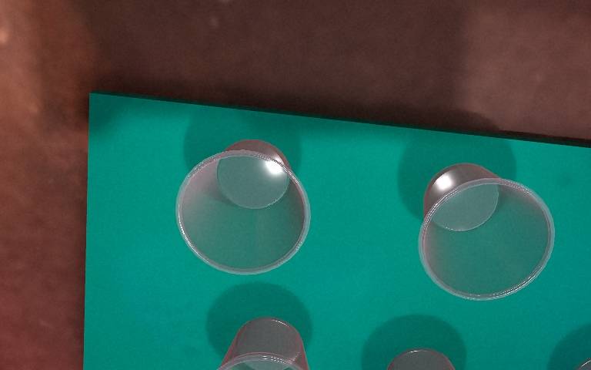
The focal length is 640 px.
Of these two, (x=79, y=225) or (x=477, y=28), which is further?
(x=79, y=225)

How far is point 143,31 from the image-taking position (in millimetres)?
218

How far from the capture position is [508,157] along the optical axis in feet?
0.734

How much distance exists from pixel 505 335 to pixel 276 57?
0.138 meters

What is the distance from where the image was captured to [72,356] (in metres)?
0.266

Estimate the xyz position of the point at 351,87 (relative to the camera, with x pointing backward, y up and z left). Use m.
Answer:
(-0.223, 0.034, -0.019)

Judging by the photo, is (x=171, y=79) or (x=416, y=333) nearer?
(x=171, y=79)

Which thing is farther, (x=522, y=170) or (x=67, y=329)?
(x=67, y=329)

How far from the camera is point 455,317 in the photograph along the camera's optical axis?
0.810 ft

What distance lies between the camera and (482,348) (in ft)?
0.825

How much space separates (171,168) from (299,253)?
5.6 centimetres

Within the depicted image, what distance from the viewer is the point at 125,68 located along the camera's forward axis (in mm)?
223

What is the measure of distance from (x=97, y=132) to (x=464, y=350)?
161 mm

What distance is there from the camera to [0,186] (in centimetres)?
24.0

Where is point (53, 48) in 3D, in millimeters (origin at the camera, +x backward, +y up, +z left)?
(-221, 47, 83)

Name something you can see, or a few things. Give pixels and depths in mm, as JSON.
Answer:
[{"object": "cup", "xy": [500, 233], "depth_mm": 222}]

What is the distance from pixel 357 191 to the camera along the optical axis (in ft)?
0.754

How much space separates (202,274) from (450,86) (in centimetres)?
11.4
